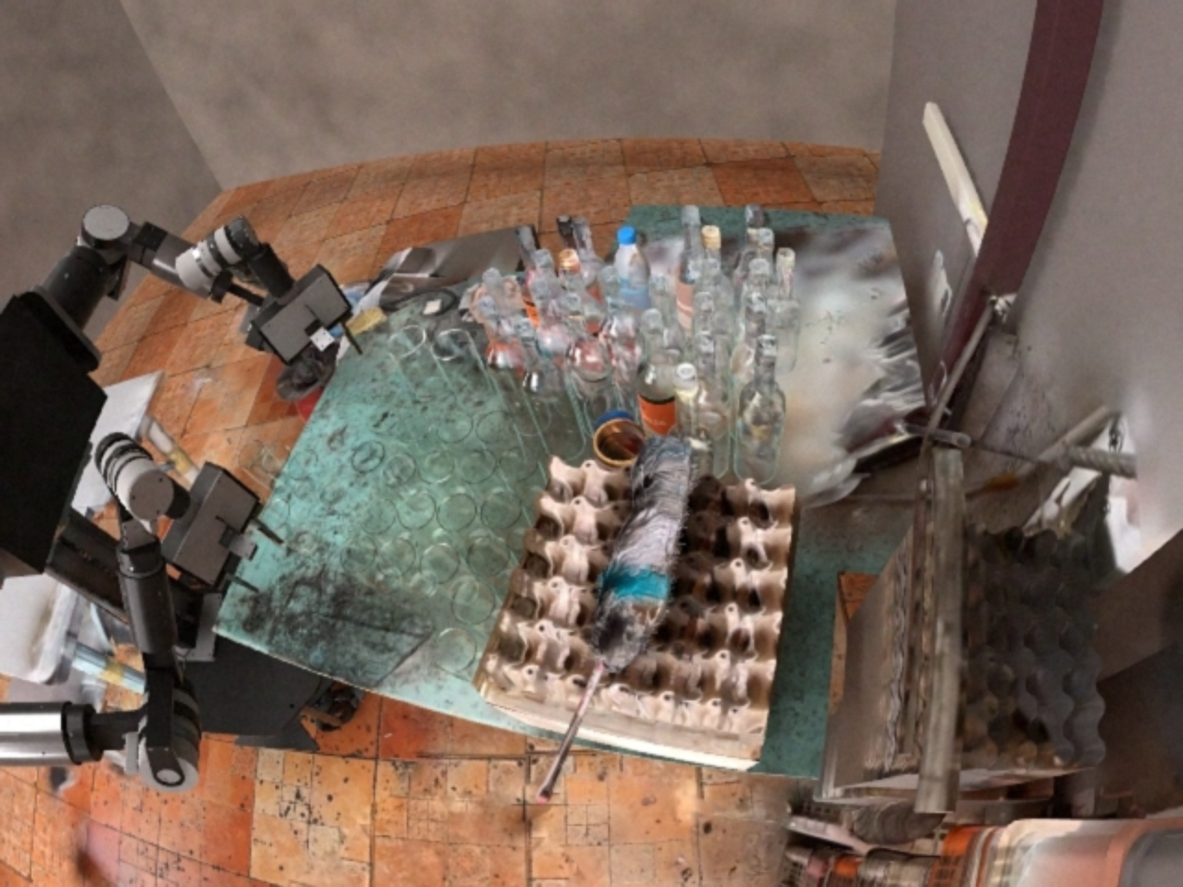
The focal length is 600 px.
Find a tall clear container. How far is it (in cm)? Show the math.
Pixel: (416, 372)
Edge pixels: (398, 330), (442, 397)
Span in the image = sqrt((442 - 398)^2 + (397 - 330)^2) = 80 px
Actual span ≈ 14.9 cm
Distance = focal length * actual span / span in the image = 600 * 14.9 / 80 = 111.8 cm
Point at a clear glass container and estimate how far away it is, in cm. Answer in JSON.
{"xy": [392, 564], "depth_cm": 84.0}
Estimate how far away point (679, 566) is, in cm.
59.0
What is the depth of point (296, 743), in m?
1.202
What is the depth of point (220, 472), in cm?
64.7
